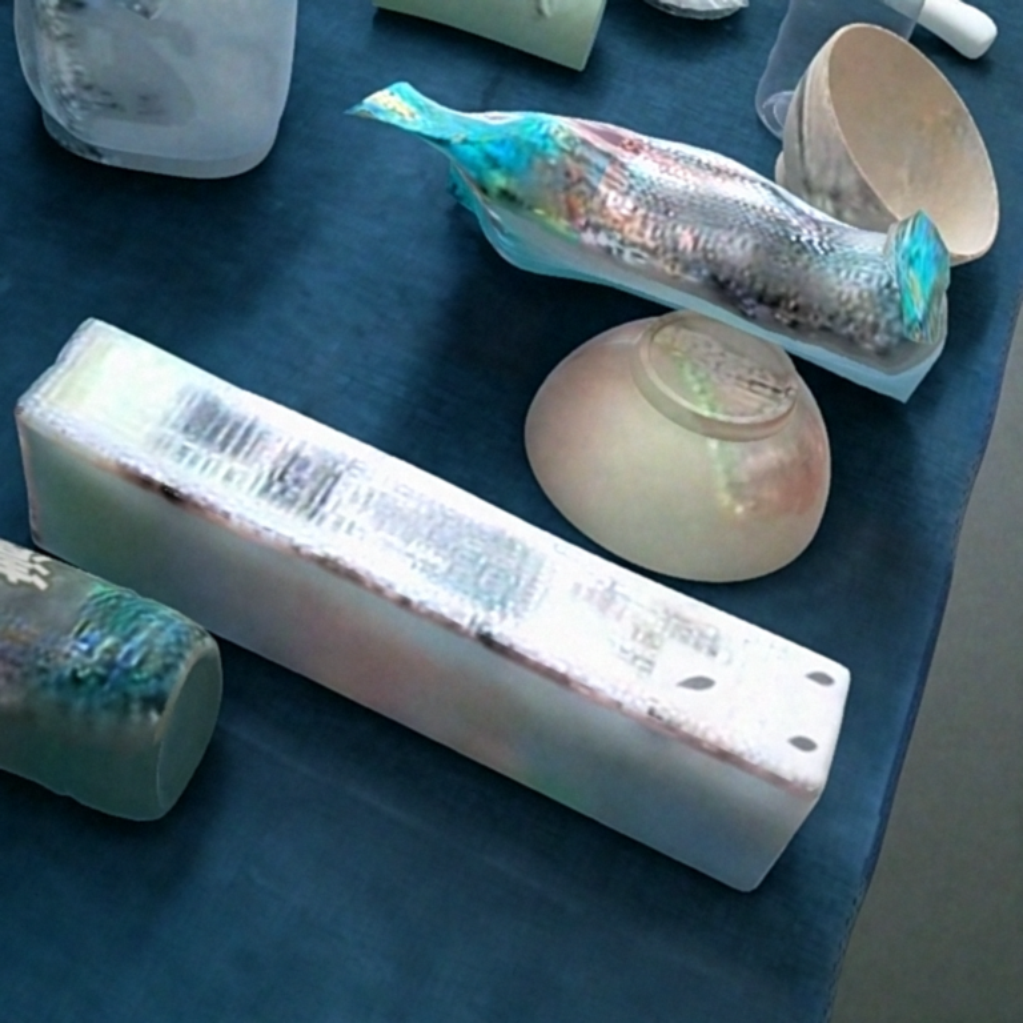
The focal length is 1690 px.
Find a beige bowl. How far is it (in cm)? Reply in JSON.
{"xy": [710, 452], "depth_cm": 59.8}
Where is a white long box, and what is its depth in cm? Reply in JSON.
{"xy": [662, 750], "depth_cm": 49.8}
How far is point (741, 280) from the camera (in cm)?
57.1
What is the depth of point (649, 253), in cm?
57.7
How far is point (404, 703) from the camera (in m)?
0.544
